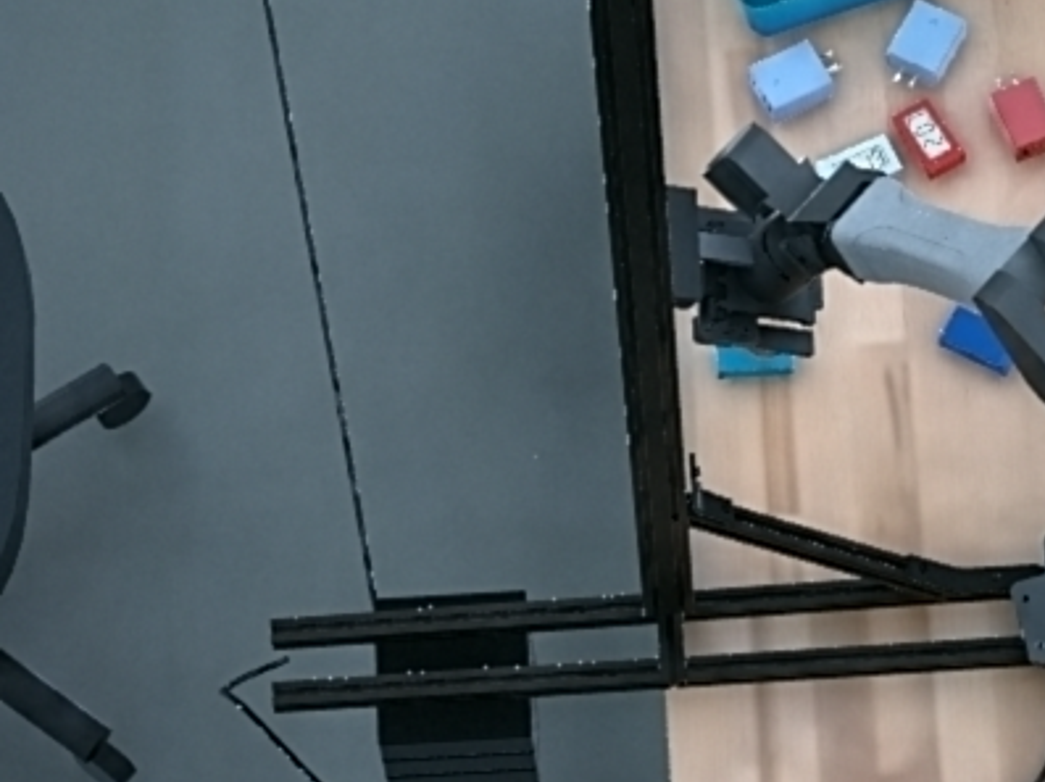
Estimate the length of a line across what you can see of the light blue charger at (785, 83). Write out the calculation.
True size ≈ 5.9 cm
Opposite edges: (758, 97), (823, 65)
Size in pixels = √((823 − 758)² + (97 − 65)²) = 72 px
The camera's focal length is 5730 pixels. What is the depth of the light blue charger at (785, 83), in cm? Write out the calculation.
Distance from the camera = focal length × true size ÷ size in pixels = 5730 × 5.9 ÷ 72 = 469.5 cm
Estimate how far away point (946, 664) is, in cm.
443.2
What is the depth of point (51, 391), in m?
5.458
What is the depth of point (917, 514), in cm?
449.9
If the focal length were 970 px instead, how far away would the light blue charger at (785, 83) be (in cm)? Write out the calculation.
Distance from the camera = focal length × true size ÷ size in pixels = 970 × 5.9 ÷ 72 = 79.5 cm
